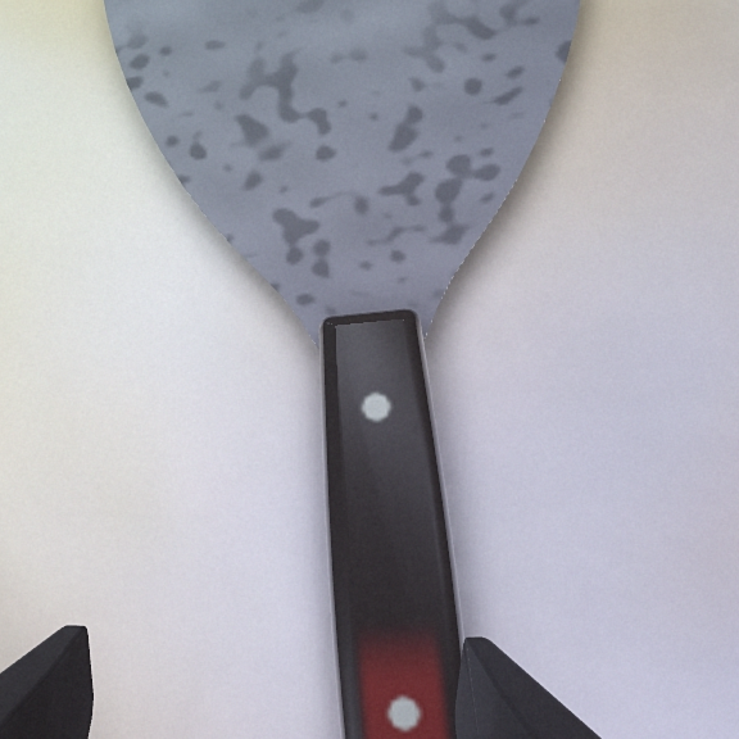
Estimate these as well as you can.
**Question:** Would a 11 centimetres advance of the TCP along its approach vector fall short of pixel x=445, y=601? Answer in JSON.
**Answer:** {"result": false}

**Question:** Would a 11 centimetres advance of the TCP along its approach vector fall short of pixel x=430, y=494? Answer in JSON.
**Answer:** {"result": false}

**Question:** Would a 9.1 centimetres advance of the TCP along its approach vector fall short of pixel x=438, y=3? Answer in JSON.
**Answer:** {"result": true}

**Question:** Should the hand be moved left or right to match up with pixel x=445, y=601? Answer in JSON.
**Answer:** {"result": "right"}

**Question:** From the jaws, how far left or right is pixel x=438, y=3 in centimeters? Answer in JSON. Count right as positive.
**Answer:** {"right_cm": 3.6}

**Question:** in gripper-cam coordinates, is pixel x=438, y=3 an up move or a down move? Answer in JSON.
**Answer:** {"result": "up"}

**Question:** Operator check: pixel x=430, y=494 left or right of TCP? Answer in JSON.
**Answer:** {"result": "right"}

